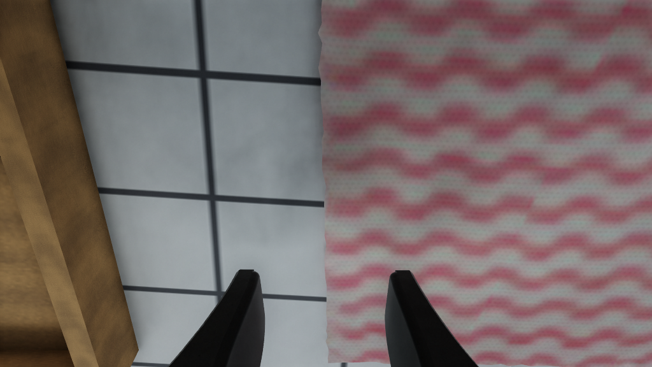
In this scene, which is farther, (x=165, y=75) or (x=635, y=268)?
(x=635, y=268)

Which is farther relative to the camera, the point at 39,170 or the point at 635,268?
the point at 635,268

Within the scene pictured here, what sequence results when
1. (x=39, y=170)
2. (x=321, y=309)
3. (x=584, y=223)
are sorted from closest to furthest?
1. (x=39, y=170)
2. (x=584, y=223)
3. (x=321, y=309)

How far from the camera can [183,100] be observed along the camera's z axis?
5.18 inches

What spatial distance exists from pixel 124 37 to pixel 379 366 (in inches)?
5.86

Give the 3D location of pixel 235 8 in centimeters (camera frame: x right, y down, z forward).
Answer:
(-2.4, -4.7, 12.0)

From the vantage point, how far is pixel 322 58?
0.124m

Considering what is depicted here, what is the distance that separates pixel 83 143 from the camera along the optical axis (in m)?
0.137

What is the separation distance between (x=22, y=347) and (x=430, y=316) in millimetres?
152

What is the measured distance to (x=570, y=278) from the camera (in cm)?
15.7

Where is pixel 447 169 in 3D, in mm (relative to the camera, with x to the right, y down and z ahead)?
(38, -4, 139)

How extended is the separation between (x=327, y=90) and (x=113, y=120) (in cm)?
6.5

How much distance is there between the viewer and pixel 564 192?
141mm

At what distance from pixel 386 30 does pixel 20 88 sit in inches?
3.65

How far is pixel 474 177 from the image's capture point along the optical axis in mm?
140

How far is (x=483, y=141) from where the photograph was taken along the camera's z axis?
13.4cm

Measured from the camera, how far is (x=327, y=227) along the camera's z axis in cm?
14.9
